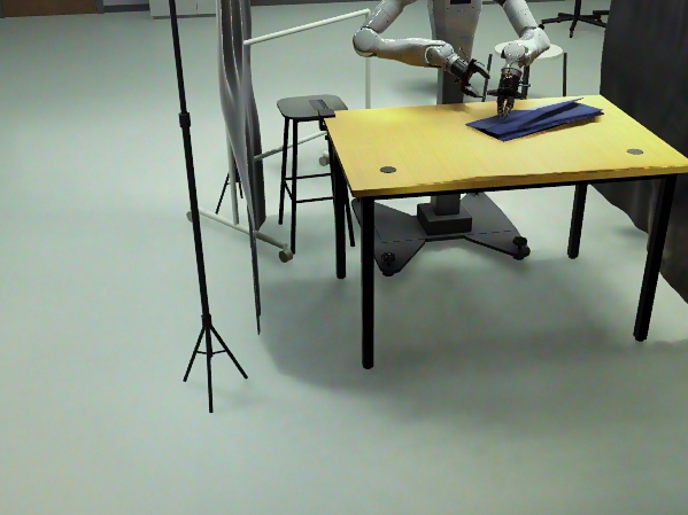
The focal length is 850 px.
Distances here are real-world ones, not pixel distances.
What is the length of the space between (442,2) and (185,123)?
4.705 ft

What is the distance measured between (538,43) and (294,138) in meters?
1.11

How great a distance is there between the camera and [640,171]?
2897 millimetres

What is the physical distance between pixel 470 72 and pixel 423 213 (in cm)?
81.5

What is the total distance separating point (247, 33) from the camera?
3.83 meters

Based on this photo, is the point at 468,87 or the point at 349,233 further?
the point at 349,233

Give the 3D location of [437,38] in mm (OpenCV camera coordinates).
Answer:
(395, -930, 3610)

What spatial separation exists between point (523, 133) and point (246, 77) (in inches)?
52.52

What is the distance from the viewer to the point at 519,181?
9.340 feet

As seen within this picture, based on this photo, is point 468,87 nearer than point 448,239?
Yes

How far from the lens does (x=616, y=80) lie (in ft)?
13.88

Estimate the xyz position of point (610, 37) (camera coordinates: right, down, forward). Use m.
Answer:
(1.322, -1.094, 4.217)

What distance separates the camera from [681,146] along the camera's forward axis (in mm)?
3652

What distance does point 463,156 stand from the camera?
3021mm

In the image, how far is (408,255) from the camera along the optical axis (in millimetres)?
3825

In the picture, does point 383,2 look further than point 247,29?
No

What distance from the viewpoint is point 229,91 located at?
10.739 feet
